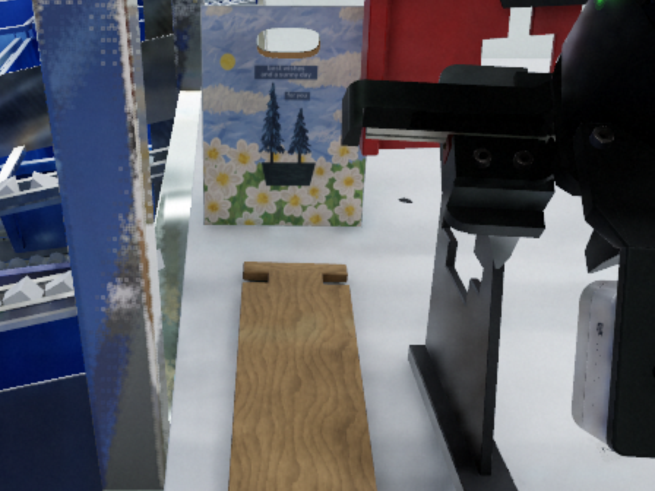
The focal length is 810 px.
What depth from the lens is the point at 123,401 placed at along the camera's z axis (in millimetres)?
425

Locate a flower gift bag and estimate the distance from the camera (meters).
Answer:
(262,104), 0.568 meters

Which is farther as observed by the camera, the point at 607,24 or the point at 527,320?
the point at 527,320

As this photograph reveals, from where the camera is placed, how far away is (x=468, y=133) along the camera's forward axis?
248mm

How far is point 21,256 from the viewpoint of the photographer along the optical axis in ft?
6.386

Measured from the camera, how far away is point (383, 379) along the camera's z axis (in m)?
0.461

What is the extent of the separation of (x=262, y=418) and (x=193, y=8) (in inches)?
26.66

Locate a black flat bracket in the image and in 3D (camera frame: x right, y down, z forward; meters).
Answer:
[458,383], at (0.064, 0.068, 0.402)

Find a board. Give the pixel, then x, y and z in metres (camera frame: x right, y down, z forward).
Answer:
[291, 389], at (-0.020, 0.078, 0.435)

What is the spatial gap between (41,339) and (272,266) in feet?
2.146

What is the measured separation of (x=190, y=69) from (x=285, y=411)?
2.212ft

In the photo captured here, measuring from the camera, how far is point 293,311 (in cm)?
49.6

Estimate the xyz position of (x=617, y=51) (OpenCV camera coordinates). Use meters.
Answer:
(0.070, -0.047, 0.203)

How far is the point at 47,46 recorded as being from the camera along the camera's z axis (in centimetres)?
32.5

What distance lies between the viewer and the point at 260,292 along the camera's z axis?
512 mm

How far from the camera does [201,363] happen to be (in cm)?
46.1

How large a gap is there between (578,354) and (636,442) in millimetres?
31

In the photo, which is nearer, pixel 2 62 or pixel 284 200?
pixel 284 200

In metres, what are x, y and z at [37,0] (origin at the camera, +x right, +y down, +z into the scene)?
(-0.116, -0.098, 0.316)

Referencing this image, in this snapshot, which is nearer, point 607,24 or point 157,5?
point 607,24
